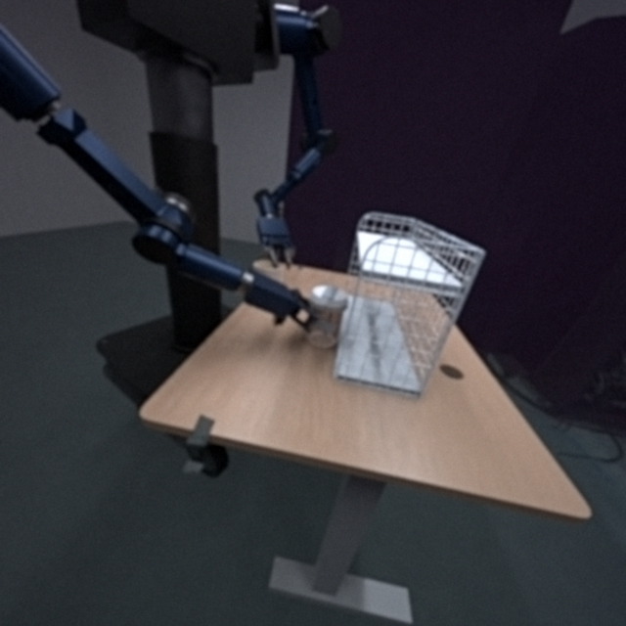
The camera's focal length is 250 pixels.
Between the point at <231, 403> and the point at <195, 93>, the lens is nearest to the point at <231, 403>.
Relative to the point at <14, 99>, the point at <483, 448> is further back by 11.6 cm.
Between the point at <240, 29> and the point at <231, 403>, the distance is 80.1 cm.
The point at <373, 471> lies at roughly 31.3 cm from the camera.
From the look of it, the point at <240, 29> is 57.5 cm from the camera.
In camera coordinates, the point at <280, 396> has a depth of 39.8 cm.
The distance from the point at <280, 396> to the point at <195, 93> is 67.1 cm.
